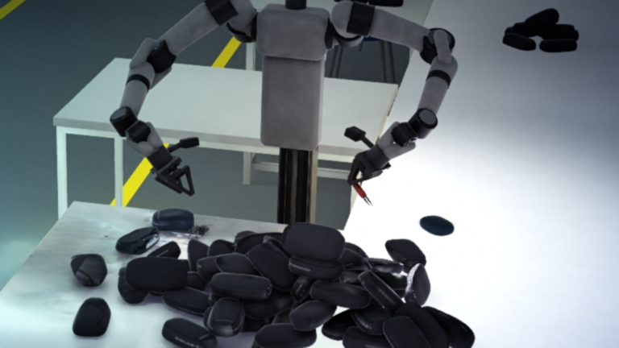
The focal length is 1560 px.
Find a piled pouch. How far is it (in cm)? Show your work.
Position in the image: (301, 269)
Endpoints: (288, 266), (343, 271)
Size in the image = √((343 - 288)² + (271 - 266)²) = 55 px
True size ≈ 13.5 cm
Distance = focal length × true size / size in the image = 1560 × 13.5 / 55 = 382.9 cm
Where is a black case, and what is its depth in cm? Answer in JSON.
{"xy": [146, 241], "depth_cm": 405.6}
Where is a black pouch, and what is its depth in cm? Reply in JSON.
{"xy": [186, 300], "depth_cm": 372.7}
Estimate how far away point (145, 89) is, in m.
4.191
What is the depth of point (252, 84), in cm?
538.4
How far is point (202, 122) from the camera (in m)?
5.007
